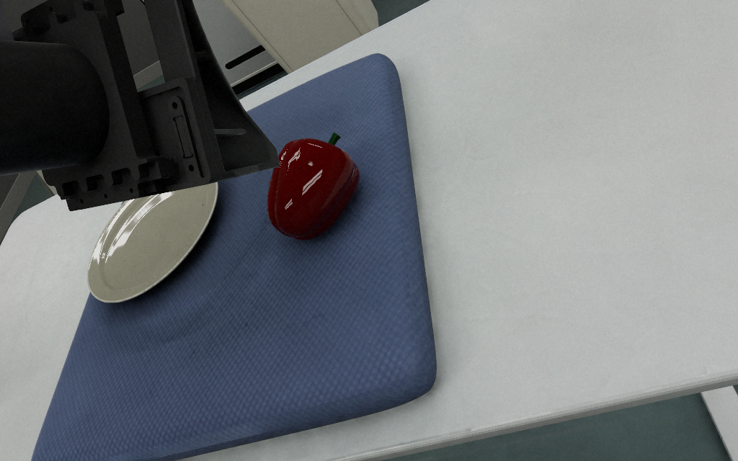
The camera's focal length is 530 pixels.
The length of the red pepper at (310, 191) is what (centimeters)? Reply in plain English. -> Roughly 11 centimeters at its longest.
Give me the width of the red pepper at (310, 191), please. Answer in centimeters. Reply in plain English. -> The red pepper at (310, 191): about 7 centimeters.
